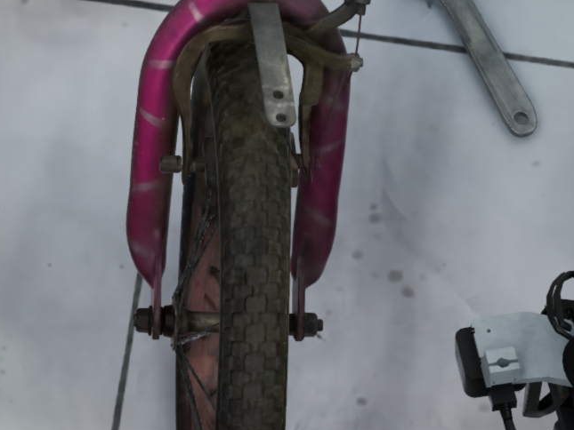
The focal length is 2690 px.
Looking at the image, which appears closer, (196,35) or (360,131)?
(196,35)

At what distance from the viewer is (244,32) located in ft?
5.413

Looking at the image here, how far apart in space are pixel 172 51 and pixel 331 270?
14.97 inches

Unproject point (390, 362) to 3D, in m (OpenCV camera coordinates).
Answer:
(0.076, 0.110, 1.988)

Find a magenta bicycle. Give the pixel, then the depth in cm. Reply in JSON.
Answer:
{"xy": [278, 10], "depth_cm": 164.3}

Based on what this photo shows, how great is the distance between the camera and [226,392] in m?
1.605

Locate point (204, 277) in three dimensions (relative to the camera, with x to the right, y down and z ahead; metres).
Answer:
(-0.060, 0.045, 1.936)

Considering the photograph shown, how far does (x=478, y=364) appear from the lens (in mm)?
1744

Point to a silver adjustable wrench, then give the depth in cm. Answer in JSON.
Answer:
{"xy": [496, 78], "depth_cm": 207.0}

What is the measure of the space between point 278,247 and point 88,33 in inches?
20.33

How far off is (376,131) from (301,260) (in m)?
0.298

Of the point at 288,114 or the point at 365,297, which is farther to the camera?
the point at 365,297

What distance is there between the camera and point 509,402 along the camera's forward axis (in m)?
1.731

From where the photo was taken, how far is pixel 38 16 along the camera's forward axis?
6.831 feet

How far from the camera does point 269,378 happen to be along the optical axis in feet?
5.254

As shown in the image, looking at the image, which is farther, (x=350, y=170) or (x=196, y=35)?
(x=350, y=170)

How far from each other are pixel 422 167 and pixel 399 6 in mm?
138

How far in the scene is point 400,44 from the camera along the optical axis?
6.851ft

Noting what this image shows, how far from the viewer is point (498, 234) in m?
2.032
